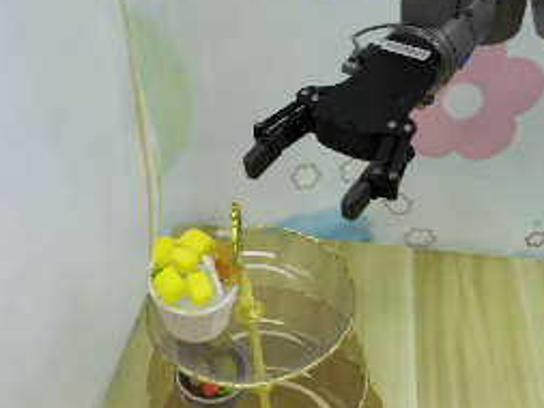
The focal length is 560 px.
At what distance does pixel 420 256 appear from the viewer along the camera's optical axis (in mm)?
783

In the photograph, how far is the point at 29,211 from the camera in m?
0.41

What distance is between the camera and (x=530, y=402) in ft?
1.98

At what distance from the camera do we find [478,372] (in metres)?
0.64

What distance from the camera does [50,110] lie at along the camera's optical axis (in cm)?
40.6

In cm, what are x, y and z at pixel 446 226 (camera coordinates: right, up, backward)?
(23.9, -3.7, -77.0)

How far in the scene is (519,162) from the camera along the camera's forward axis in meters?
0.68

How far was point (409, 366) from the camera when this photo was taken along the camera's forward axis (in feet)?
2.11

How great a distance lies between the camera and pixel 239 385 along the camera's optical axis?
1.190ft
